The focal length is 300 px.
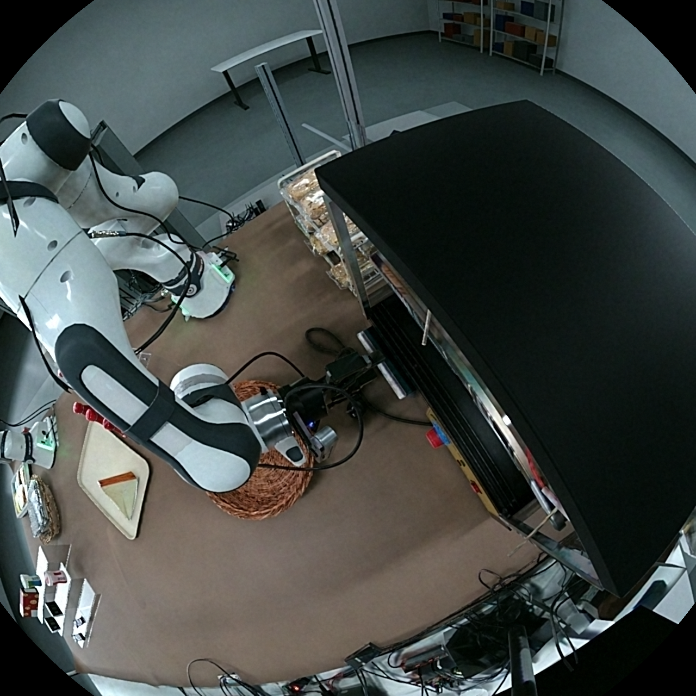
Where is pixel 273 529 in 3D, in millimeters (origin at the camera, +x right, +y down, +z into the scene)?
(-159, 390, 541)

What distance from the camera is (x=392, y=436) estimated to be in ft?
1.87

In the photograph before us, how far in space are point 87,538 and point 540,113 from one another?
61.90 inches

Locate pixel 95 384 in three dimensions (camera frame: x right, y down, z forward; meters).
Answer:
(-0.210, 0.030, 0.184)

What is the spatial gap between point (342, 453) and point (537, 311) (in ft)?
1.60

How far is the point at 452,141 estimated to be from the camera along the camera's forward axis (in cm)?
24.8

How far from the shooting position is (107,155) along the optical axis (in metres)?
0.69

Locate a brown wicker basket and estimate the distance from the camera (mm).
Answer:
[48, 496], 646 mm

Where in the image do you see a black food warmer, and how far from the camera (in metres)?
(554, 233), 0.189 metres

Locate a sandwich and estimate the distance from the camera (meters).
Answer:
[117,493], 0.563 meters

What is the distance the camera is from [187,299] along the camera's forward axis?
67.3 centimetres

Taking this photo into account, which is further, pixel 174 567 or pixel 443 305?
pixel 174 567

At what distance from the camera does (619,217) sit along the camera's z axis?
0.18 metres

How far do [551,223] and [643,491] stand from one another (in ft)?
0.72

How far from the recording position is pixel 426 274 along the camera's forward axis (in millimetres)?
197

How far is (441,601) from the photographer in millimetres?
424

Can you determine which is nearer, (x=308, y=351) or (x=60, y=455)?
(x=308, y=351)

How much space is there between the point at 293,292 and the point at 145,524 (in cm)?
77.5

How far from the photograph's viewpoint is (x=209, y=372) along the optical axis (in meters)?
0.36

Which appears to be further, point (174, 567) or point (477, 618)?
point (174, 567)
